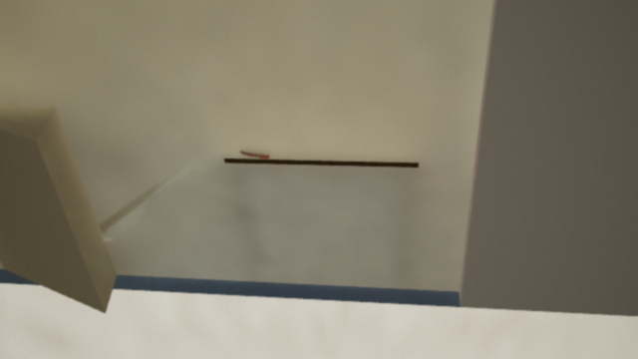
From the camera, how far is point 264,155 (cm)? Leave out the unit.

272

